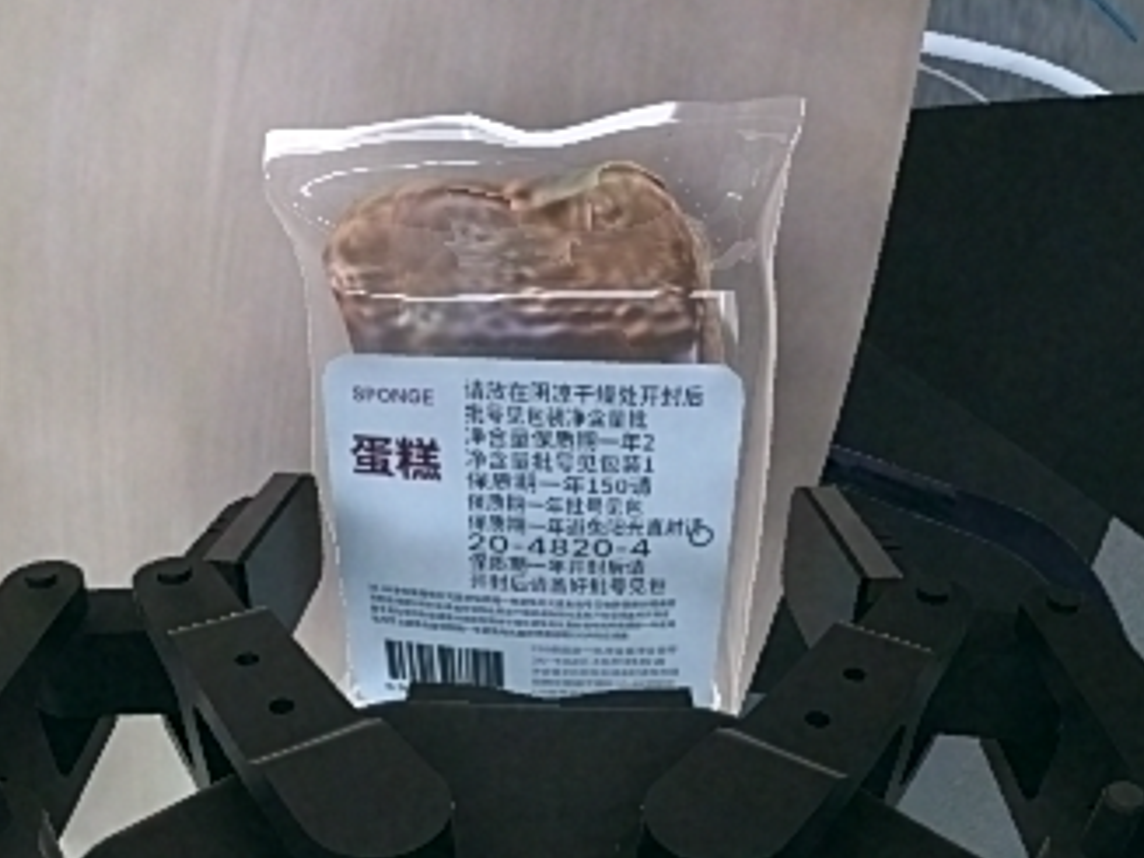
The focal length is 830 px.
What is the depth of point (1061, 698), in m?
0.08
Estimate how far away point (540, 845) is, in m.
0.06
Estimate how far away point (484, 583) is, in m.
0.13
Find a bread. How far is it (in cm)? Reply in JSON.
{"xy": [526, 523], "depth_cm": 13.1}
